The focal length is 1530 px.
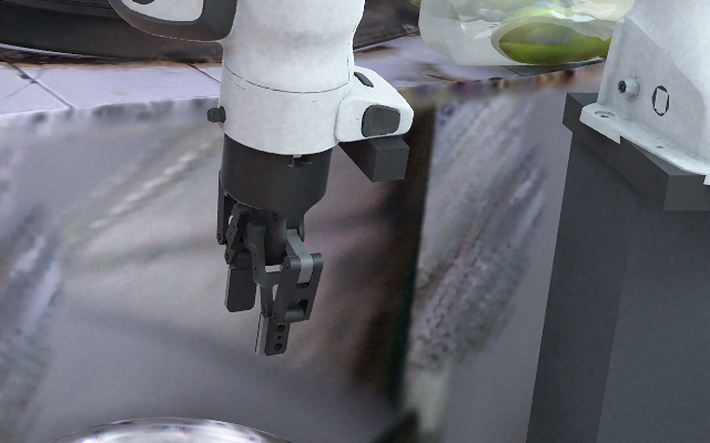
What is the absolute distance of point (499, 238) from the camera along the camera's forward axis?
1508 millimetres

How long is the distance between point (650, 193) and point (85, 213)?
451 millimetres

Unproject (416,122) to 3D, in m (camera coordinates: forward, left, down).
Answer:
(1.394, -0.056, -0.090)

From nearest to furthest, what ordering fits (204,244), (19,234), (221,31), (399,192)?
(221,31) < (19,234) < (204,244) < (399,192)

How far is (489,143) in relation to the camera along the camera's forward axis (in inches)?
57.22

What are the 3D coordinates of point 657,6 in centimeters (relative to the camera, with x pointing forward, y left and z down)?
(118.9, -23.5, -16.8)

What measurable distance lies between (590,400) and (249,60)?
470 millimetres

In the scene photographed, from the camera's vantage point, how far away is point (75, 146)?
1.218 m

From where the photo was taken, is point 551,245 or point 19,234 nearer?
point 19,234

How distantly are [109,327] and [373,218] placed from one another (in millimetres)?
268

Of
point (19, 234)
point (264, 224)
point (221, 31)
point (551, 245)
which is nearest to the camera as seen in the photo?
point (221, 31)

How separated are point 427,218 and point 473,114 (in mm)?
107

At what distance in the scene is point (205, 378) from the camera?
1369mm

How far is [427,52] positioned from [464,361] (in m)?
0.314

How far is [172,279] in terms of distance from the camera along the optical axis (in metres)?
1.311

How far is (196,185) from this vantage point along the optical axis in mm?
1291

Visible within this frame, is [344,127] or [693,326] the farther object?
[693,326]

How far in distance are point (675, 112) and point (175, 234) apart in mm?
427

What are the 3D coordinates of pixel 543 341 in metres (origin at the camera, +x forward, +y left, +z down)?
(1.384, -0.170, 0.109)

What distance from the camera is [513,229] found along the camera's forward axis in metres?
1.514

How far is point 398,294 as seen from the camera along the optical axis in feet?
4.793

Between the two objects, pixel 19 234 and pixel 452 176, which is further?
pixel 452 176

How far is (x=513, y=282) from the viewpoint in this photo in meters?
1.543
